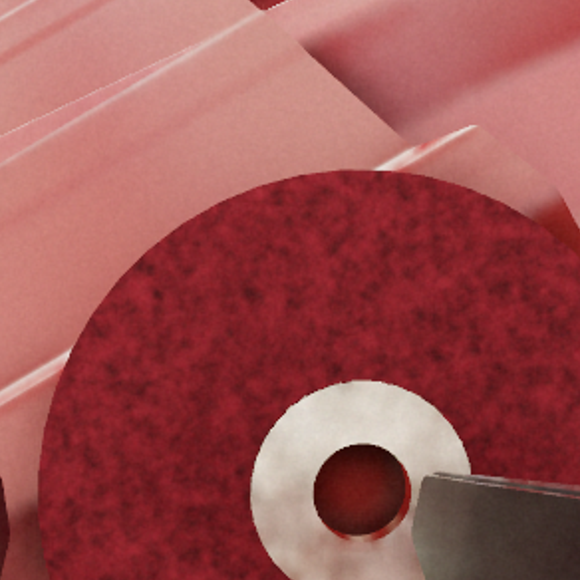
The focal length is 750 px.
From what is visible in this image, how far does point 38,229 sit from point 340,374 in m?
0.103

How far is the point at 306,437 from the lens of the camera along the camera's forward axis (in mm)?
123

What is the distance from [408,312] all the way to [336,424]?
2.1cm

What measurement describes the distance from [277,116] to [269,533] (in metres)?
0.109

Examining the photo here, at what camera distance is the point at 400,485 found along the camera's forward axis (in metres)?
0.132

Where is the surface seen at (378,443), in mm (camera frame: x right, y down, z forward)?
(13, 25, 125)

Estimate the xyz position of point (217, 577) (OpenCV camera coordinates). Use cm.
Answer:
(-1.2, 4.6, 12.2)

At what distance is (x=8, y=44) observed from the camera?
9.46 inches

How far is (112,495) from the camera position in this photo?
0.388 ft

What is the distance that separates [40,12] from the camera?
9.71 inches

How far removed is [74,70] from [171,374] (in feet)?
0.468

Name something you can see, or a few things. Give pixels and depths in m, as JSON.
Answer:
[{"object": "cutting disc", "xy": [416, 304], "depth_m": 0.126}]

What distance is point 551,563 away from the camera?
0.236 feet

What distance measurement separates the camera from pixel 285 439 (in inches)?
4.81

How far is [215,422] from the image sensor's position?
0.121 meters
